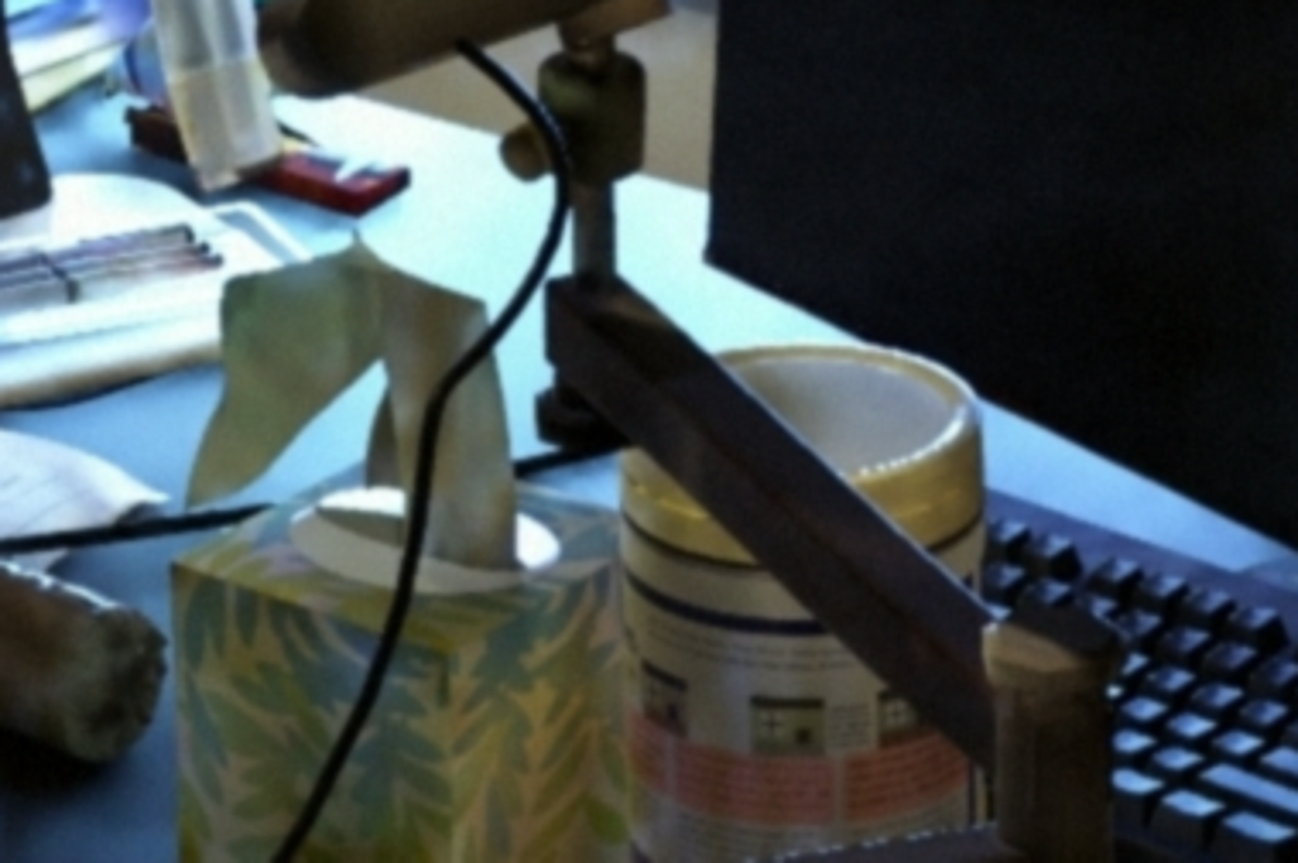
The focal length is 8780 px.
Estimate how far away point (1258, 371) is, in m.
2.752
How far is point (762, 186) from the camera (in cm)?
293.7
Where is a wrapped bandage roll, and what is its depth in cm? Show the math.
Pixel: (111, 655)
Edges: (6, 728), (62, 582)
Size in the image = sqrt((62 - 6)^2 + (728 - 582)^2) = 156 px
Real size: about 5.1 cm
Distance from the camera = focal length * real size / size in the image = 8780 * 5.1 / 156 = 287.0 cm
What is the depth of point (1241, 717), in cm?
276.7
